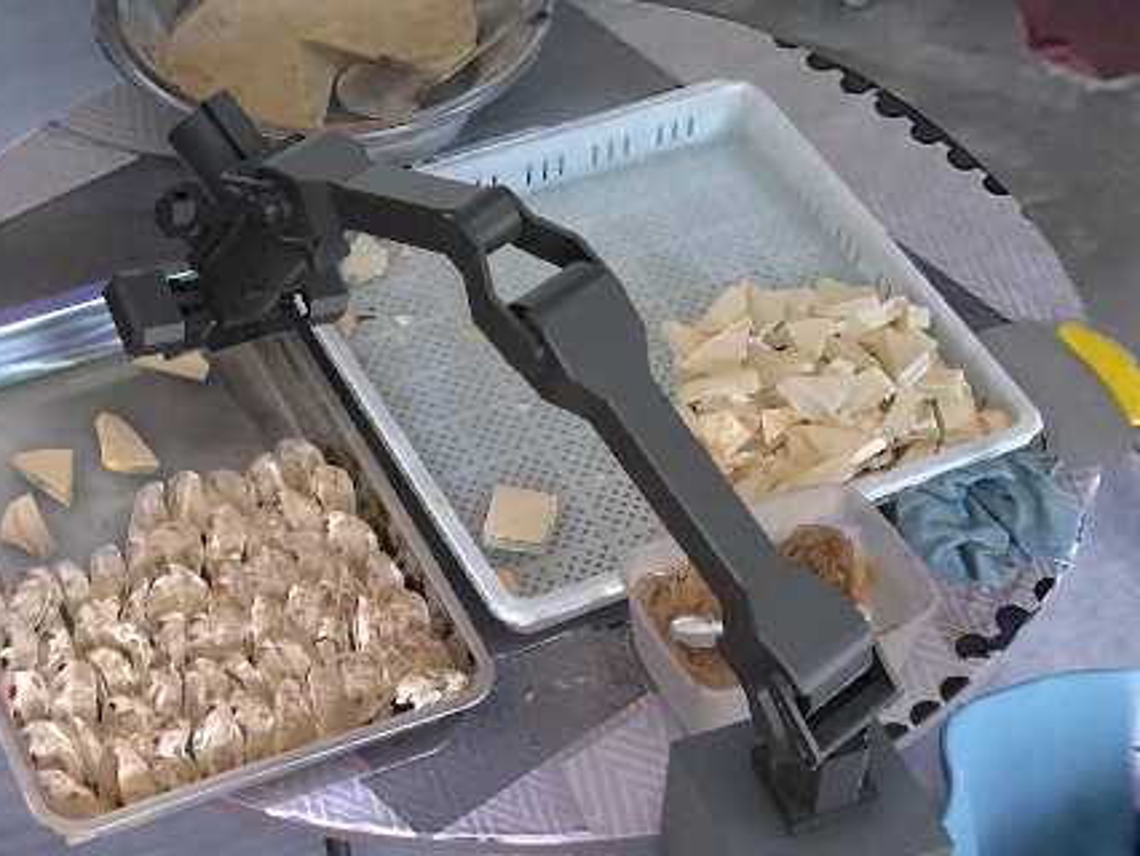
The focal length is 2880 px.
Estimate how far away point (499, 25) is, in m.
2.498
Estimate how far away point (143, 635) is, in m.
2.067
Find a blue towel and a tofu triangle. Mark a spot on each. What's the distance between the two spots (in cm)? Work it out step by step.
Blue towel: pixel (1012, 506), depth: about 218.9 cm
Tofu triangle: pixel (715, 354), depth: about 224.4 cm
Offset across the image: about 25.0 cm
Depth offset = 224.4 - 218.9 = 5.5 cm
Total distance = sqrt(offset across the image^2 + depth offset^2) = sqrt(25.0^2 + 5.5^2) = 25.6 cm
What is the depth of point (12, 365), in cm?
226.7
